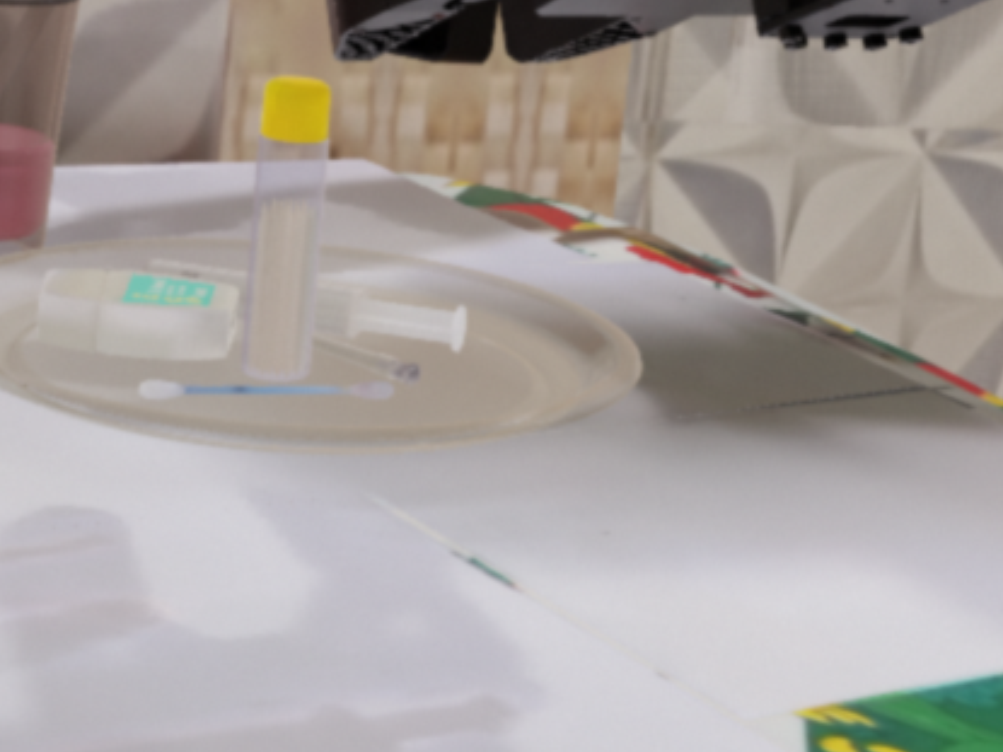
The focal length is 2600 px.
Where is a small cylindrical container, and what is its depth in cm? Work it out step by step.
Position in the image: (279, 175)
Edge pixels: (274, 381), (293, 143)
Size in pixels = sqrt((293 - 274)^2 + (381 - 143)^2) = 239 px
Real size: about 7.7 cm
Distance from the camera = focal length * real size / size in pixels = 2600 * 7.7 / 239 = 83.8 cm
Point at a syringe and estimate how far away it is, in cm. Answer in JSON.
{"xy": [356, 308], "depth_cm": 87.9}
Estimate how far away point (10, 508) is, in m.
0.707
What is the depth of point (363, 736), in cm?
58.5
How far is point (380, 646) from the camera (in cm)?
63.8
